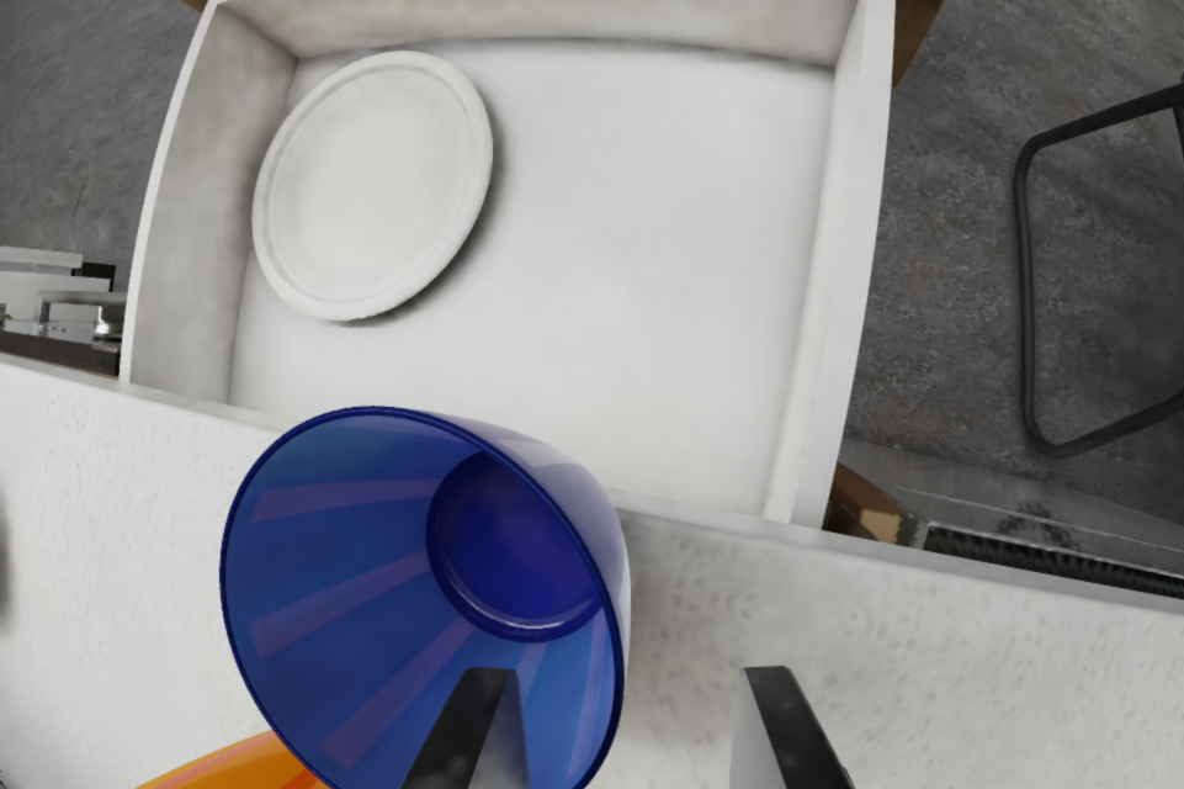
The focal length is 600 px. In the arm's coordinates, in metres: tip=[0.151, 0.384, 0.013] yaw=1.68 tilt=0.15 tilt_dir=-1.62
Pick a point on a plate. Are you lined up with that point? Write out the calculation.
Plate: pixel (370, 178)
Going straight down, the gripper lands at: (676, 552)
Error right in the image ≈ -0.200 m
Error up in the image ≈ 0.182 m
Image right, in the arm's axes = (cos(yaw), sin(yaw)) = (cos(1.68), sin(1.68)) = (-0.109, 0.994)
Image up, in the arm's axes = (-sin(yaw), cos(yaw)) = (-0.994, -0.109)
Move = error right · image right + error up · image up = -0.200 · (-0.109, 0.994) + 0.182 · (-0.994, -0.109) = (-0.159, -0.219) m
Goal = tip + move = (0.151, 0.384) + (-0.159, -0.219) = (-0.008, 0.165) m
Distance to move = √((-0.159)² + (-0.219)²) = 0.271 m
Lined up (within 0.02 m)? 0.271 ≥ 0.02, so no
